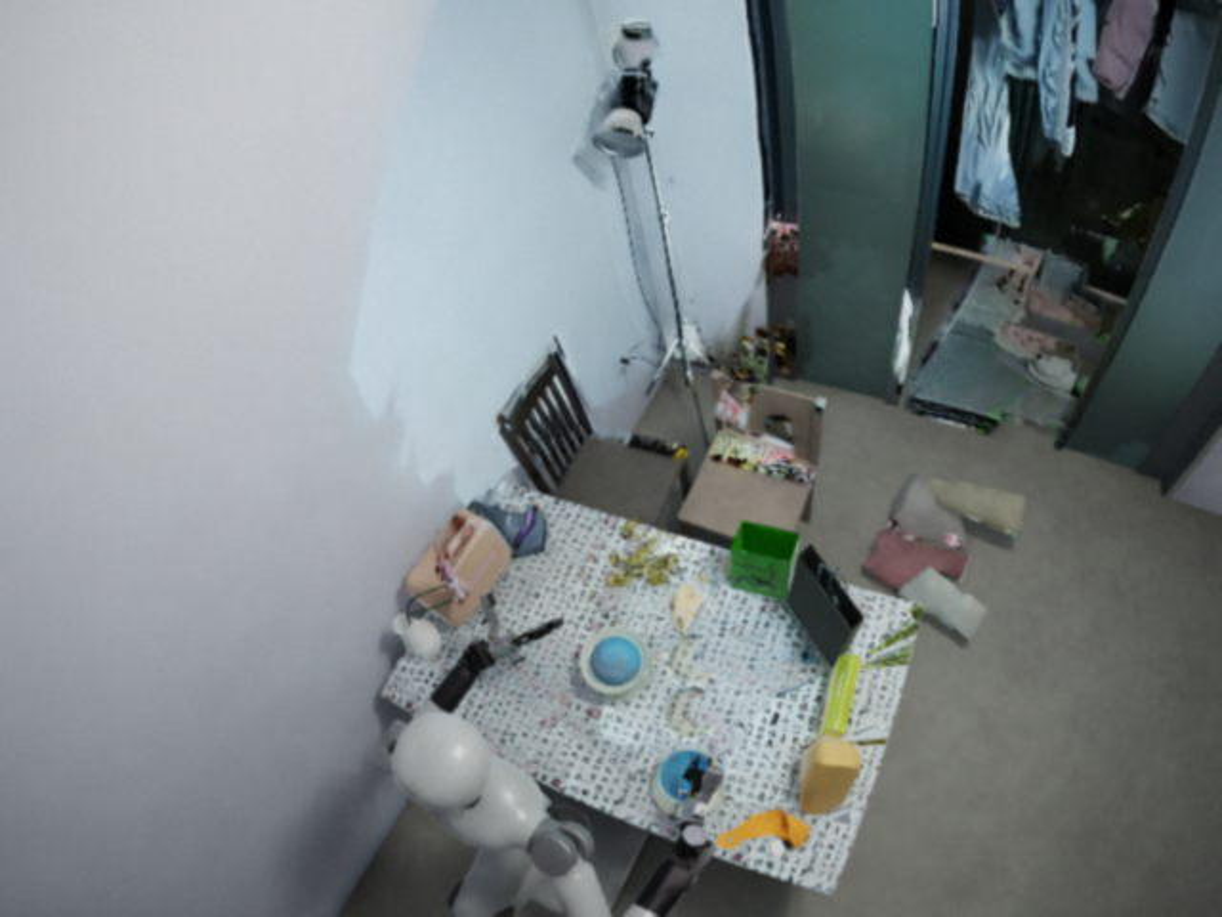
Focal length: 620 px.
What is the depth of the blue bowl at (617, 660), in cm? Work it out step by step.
Real size: about 14.2 cm
Edge pixels: (590, 661), (641, 661)
Apparent size = 641 - 590 = 51 px
Depth = focal length * real size / apparent size = 620 * 14.2 / 51 = 172.6 cm
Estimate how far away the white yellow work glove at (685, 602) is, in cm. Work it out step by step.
Real size: about 17.2 cm
Edge pixels: (674, 623), (701, 575)
Apparent size = sqrt((701 - 674)^2 + (623 - 575)^2) = 55 px
Depth = focal length * real size / apparent size = 620 * 17.2 / 55 = 193.9 cm
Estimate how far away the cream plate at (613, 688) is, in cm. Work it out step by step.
Real size: about 19.8 cm
Edge pixels: (590, 684), (638, 636)
Apparent size = sqrt((638 - 590)^2 + (684 - 636)^2) = 68 px
Depth = focal length * real size / apparent size = 620 * 19.8 / 68 = 180.5 cm
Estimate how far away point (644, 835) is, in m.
1.938
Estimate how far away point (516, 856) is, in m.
1.434
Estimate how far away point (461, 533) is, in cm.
187.2
